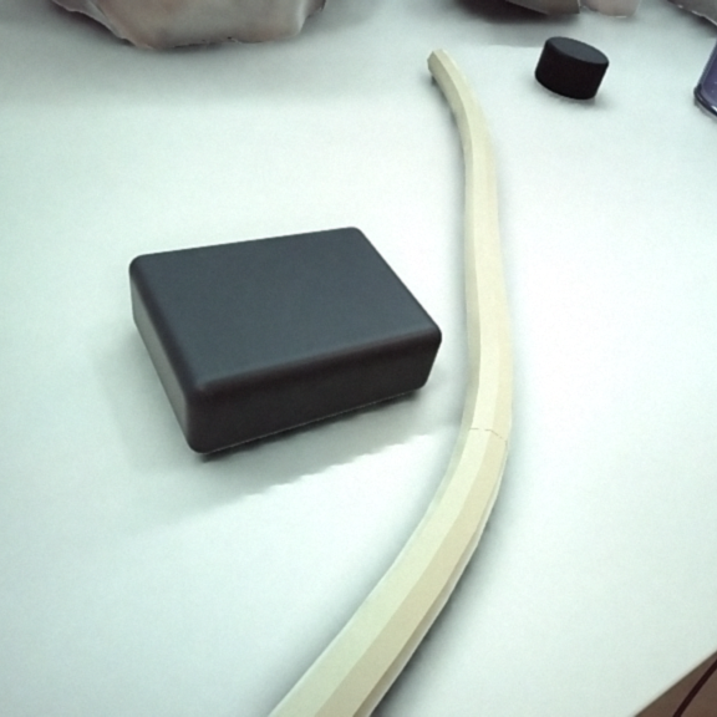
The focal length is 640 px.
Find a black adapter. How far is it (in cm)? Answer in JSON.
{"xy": [285, 310], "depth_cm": 11.3}
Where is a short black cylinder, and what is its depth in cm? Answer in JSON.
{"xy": [560, 64], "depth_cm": 26.6}
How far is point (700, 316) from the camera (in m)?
0.18
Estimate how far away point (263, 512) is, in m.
0.10
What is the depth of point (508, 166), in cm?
21.5
